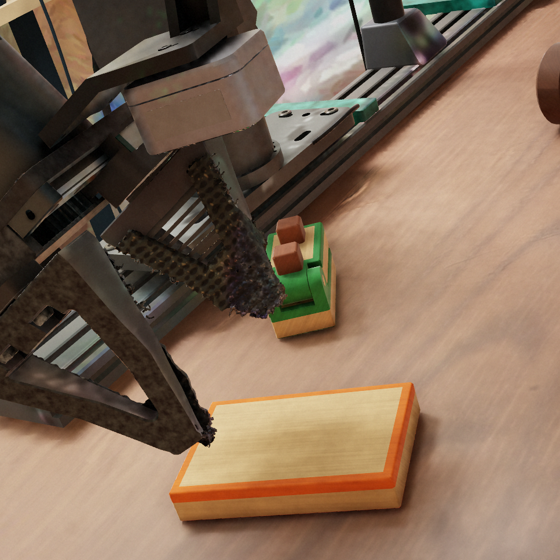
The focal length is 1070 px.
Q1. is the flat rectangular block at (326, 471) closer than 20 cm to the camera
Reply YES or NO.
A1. NO

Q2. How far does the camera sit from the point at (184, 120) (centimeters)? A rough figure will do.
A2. about 34 cm

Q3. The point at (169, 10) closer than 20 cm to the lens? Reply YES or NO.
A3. NO

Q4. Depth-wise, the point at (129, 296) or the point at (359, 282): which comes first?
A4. the point at (129, 296)

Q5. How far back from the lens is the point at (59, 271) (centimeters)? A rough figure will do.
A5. about 32 cm

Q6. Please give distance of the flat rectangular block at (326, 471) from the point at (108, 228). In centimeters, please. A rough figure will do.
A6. about 14 cm

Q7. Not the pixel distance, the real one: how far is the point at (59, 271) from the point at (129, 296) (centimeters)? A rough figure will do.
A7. about 3 cm

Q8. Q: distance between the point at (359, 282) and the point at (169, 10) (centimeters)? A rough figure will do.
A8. about 26 cm

